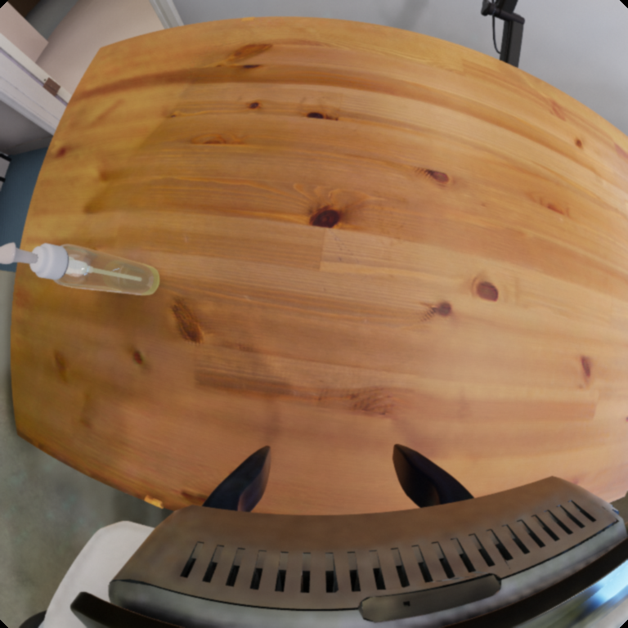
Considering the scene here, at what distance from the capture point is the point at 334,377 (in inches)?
12.10

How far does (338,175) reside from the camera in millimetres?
307

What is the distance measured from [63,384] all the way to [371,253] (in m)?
0.44

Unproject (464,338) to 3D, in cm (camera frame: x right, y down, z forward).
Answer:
(16.6, 2.7, 30.5)

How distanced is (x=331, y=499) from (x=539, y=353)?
310mm

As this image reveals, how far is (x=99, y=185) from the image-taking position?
312 mm

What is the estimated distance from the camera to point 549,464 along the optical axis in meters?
0.30

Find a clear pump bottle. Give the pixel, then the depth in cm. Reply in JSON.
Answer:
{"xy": [123, 280], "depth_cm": 24.2}

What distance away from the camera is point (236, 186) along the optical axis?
30.9cm

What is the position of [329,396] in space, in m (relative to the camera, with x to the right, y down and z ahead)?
(0.016, 0.086, 0.307)

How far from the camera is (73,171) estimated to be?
314 mm

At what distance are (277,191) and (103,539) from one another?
12.76 inches

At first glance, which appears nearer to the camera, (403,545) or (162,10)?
(403,545)

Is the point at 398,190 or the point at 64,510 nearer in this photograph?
the point at 398,190

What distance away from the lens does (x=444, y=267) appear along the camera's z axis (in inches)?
12.02

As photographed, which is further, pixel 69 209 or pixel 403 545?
pixel 69 209

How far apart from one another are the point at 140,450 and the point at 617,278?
2.402 ft

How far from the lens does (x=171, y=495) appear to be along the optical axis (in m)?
0.31
